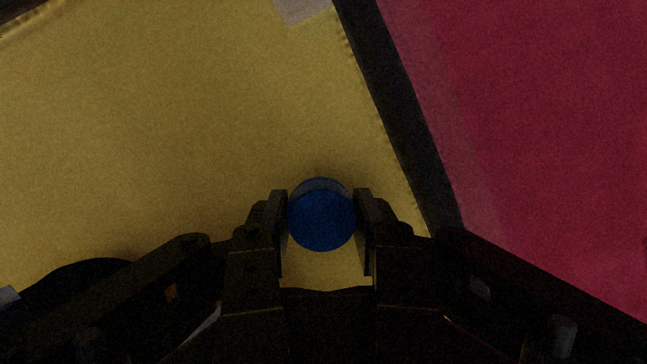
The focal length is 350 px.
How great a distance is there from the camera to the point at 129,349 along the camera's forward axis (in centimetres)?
8.2

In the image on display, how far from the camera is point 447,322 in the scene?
2.92 inches

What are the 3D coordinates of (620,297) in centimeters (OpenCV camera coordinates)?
(17.1, 6.7, 20.2)

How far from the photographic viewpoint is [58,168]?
167 mm

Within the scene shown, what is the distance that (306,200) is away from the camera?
0.14m

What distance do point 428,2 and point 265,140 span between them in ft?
0.30

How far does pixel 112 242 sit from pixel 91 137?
0.06 meters

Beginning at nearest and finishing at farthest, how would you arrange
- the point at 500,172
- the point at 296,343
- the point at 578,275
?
1. the point at 296,343
2. the point at 500,172
3. the point at 578,275

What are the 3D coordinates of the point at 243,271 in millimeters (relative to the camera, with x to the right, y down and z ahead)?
(-19, 21, 81)

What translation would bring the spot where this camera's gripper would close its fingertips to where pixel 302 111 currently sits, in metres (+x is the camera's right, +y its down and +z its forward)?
(-0.008, -0.047, 0.010)

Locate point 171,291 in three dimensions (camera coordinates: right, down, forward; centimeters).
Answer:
(-8.3, 6.0, 19.2)

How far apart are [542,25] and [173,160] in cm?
17.7

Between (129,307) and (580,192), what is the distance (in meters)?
0.20

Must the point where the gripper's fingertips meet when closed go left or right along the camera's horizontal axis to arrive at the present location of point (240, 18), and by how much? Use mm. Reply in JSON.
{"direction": "left", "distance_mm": 34}

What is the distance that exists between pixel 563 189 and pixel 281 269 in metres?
0.15

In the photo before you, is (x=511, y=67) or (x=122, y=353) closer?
(x=122, y=353)

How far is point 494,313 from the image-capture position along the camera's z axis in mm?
91

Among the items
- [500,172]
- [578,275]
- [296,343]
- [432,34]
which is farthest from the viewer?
[578,275]

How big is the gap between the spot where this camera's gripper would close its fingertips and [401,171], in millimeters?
49

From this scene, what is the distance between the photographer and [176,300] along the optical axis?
11.0 centimetres

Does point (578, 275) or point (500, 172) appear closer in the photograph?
point (500, 172)

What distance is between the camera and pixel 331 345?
6.8cm

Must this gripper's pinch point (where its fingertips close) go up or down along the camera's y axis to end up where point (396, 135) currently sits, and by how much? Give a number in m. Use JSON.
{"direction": "up", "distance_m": 0.036}

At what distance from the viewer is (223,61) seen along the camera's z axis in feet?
0.50

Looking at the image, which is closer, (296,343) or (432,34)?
(296,343)

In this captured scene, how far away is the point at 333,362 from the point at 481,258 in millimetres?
53

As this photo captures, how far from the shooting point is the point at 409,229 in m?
0.11
